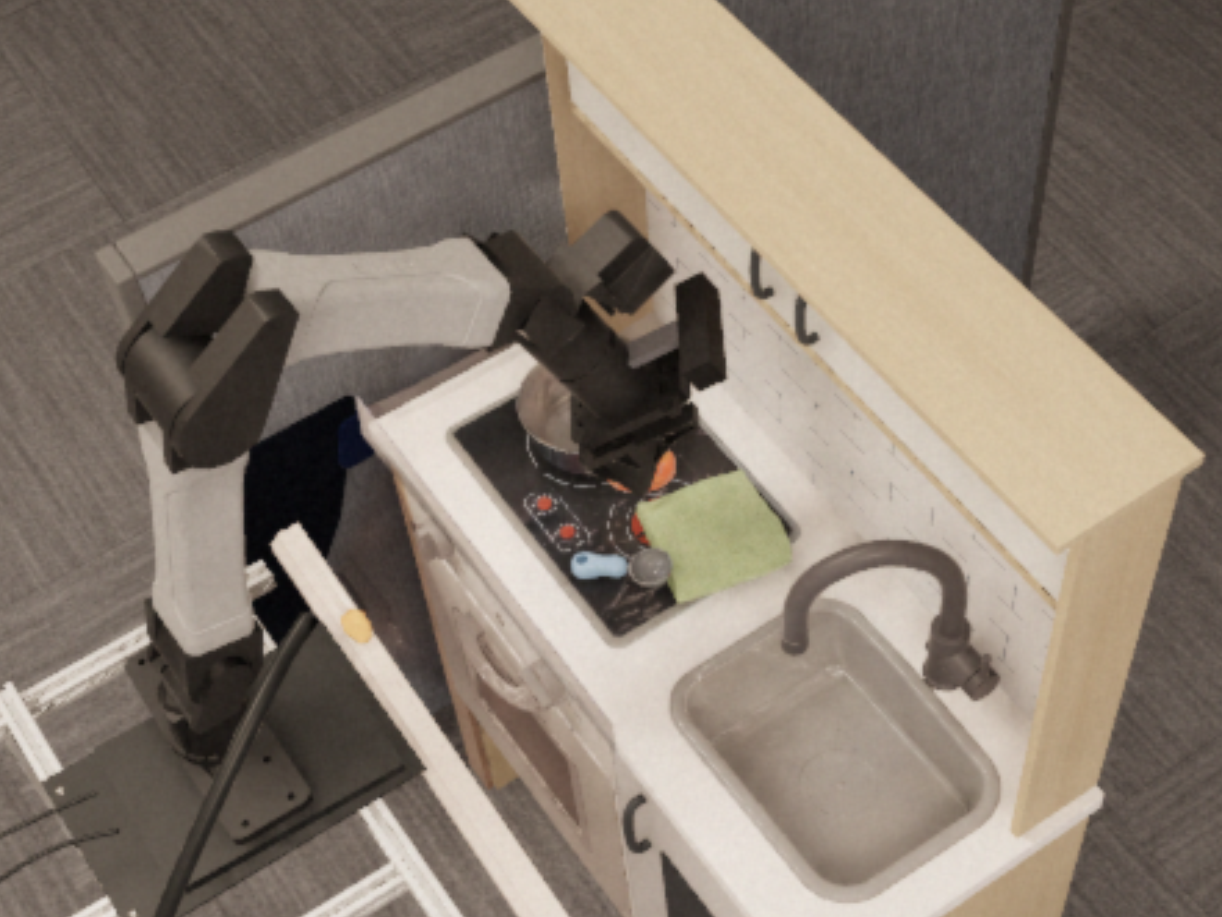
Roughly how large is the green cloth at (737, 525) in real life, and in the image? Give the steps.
True size ≈ 9.8 cm
Opposite edges: (668, 551), (775, 512)
Size in the image = √((775 - 668)² + (551 - 512)²) = 114 px
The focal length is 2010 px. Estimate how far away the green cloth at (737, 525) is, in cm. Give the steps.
Distance = focal length × true size / size in the image = 2010 × 9.8 / 114 = 172.8 cm
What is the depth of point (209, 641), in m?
1.45
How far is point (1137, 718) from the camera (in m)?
2.31
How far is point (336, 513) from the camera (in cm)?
196.9
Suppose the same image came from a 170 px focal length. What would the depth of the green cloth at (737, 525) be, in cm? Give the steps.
Distance = focal length × true size / size in the image = 170 × 9.8 / 114 = 14.6 cm
